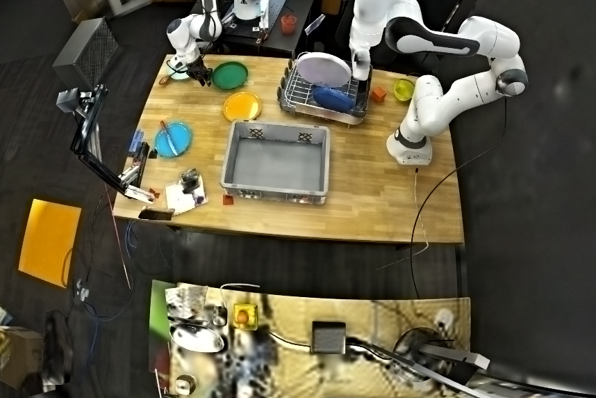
Operator: Can I get the width of the gray bin @ <278, 161> in m? Digits only.
Robot: 0.40
Operator: Distance of the dark blue plate @ <335, 103> from the lens in m? Digits only.
Robot: 1.23
Operator: Give the depth of the blue plate @ <184, 136> relative to the camera. Use m. Digits only.
Robot: 1.23
